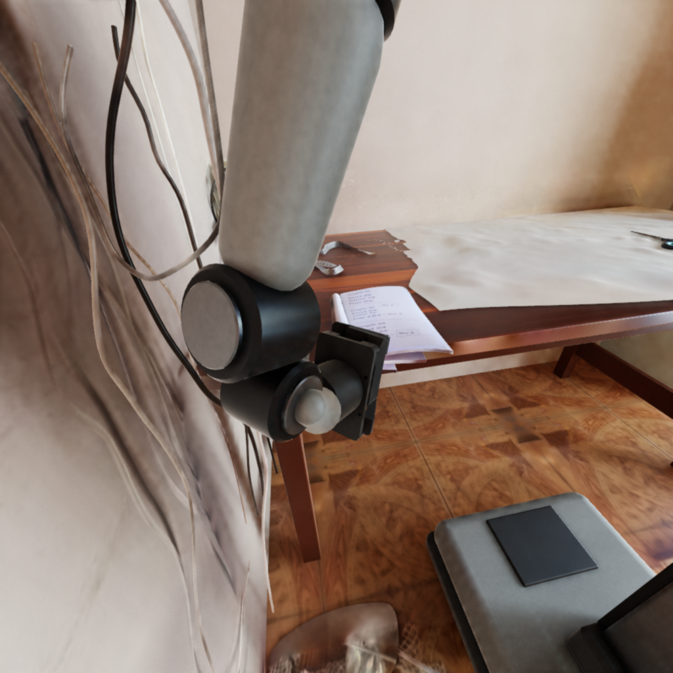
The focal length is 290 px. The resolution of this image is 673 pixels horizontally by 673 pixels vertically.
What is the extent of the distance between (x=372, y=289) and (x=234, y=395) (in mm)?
406

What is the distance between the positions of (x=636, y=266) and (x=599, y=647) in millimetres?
763

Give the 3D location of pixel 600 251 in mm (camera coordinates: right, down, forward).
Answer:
(682, -220, 761)

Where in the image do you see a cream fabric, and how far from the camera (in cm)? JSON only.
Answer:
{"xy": [495, 272], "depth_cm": 67.4}

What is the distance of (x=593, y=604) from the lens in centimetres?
65.2

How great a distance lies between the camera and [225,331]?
5.68 inches

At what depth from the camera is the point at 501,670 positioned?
587 millimetres

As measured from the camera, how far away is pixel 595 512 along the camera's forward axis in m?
0.814

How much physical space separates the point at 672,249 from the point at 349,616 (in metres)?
1.261

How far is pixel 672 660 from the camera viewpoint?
0.439 meters

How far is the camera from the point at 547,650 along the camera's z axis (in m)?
0.597

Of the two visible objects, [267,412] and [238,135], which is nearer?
[238,135]

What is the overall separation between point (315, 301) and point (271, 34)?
116 mm

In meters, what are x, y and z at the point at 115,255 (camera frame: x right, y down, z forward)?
(-0.185, -0.068, 0.247)

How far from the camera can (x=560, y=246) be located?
2.665ft

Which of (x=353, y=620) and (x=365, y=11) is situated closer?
(x=365, y=11)

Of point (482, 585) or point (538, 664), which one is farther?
point (482, 585)

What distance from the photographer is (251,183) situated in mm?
128
